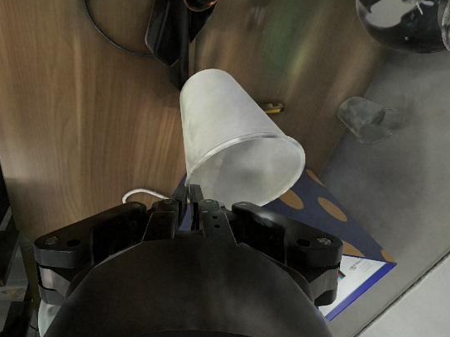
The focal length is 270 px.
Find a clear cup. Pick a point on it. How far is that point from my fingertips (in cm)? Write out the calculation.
Where the fingertips would meet: at (188, 198), depth ≈ 20.2 cm
Clear cup: at (375, 125), depth ≈ 47.7 cm
Ahead = object depth − fingertip depth = 47.7 − 20.2 = 27.5 cm
Right of the fingertips ≈ 32.6 cm
Down from the fingertips ≈ -8.9 cm
Distance = √(ahead² + right² + down²) = √(27.5² + 32.6² + (-8.9)²) = 43.6 cm
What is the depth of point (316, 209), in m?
0.413
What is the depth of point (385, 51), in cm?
44.8
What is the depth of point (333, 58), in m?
0.437
